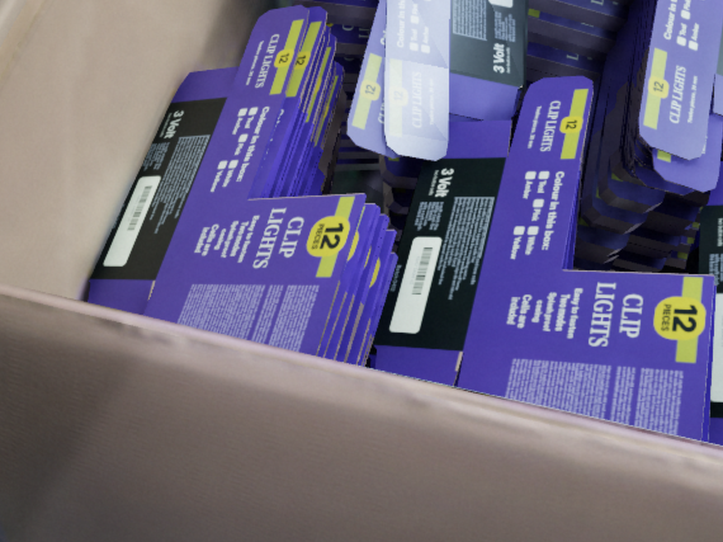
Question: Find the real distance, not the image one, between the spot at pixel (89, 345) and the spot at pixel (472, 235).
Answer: 0.19 m

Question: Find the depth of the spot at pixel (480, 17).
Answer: 0.49 m

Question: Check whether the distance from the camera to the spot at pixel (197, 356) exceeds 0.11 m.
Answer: yes

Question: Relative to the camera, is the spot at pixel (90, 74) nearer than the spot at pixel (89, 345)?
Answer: no

